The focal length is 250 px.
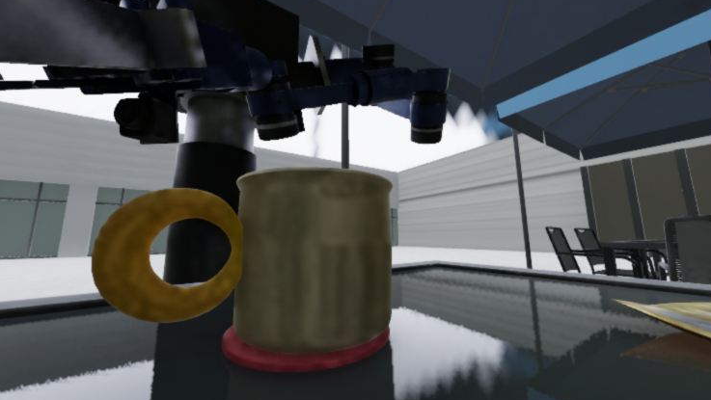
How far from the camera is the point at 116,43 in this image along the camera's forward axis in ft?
0.32

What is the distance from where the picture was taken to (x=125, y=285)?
85 millimetres

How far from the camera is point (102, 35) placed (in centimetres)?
9.2

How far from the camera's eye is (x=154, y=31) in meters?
0.11

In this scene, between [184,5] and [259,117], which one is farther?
[259,117]

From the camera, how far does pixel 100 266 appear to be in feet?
0.27

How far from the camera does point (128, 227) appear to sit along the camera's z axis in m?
0.09

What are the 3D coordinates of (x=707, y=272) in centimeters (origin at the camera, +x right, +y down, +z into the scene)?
(146.9, 30.1, 104.7)

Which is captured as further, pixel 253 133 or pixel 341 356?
pixel 253 133

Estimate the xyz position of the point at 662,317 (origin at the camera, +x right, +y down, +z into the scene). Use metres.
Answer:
(0.158, 0.060, 0.129)

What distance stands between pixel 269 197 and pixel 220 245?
42.8cm

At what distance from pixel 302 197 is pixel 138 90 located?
0.14m

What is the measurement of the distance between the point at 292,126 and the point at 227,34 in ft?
0.61

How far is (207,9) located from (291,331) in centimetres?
65.6

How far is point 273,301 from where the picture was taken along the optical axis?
0.11 m

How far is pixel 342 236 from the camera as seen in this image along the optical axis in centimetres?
11.1

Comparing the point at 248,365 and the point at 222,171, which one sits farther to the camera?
the point at 222,171
